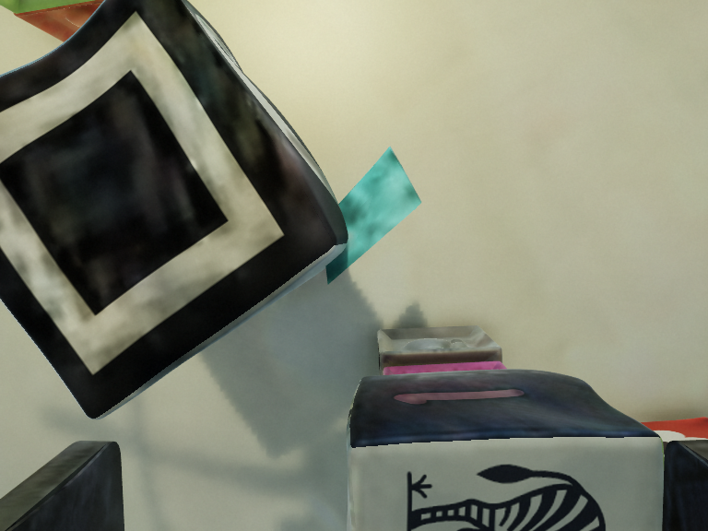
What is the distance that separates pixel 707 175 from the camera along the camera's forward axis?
32.3cm

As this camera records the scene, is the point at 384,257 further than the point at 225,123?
Yes

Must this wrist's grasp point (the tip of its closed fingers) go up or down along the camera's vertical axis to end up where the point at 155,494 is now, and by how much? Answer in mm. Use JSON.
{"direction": "down", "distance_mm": 92}

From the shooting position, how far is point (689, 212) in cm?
32.4

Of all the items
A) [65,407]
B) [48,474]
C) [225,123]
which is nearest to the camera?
[48,474]

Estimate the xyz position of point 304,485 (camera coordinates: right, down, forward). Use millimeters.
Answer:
(-27, 122, 341)

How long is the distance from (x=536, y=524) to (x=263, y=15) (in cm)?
27.6

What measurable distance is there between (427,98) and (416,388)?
186 millimetres

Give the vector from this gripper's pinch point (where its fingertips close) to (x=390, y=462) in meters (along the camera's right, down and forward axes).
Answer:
(0.003, 0.010, 0.033)

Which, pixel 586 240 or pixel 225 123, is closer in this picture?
pixel 225 123

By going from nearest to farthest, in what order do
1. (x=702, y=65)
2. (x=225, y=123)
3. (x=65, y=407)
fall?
(x=225, y=123) → (x=702, y=65) → (x=65, y=407)

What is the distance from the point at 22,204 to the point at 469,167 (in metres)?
0.234

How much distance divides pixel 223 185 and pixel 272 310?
0.205 m

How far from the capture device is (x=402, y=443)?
5.71 inches

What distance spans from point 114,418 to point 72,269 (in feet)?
0.749

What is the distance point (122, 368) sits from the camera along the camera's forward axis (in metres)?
0.142

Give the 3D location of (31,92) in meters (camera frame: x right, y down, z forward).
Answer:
(-0.072, -0.039, 0.138)

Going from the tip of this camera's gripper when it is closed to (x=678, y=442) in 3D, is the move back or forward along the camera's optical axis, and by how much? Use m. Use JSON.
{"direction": "back", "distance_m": 0.017}

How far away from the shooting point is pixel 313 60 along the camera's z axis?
322mm

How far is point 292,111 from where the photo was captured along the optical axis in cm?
32.4

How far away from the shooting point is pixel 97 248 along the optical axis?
0.455ft

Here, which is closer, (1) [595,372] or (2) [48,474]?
(2) [48,474]

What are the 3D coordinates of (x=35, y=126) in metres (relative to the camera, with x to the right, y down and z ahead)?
(-0.072, -0.031, 0.138)

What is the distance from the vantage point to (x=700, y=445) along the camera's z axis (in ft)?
0.300

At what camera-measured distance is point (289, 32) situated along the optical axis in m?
0.321

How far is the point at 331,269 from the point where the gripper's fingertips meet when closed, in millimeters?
58

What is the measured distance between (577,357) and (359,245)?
0.222 metres
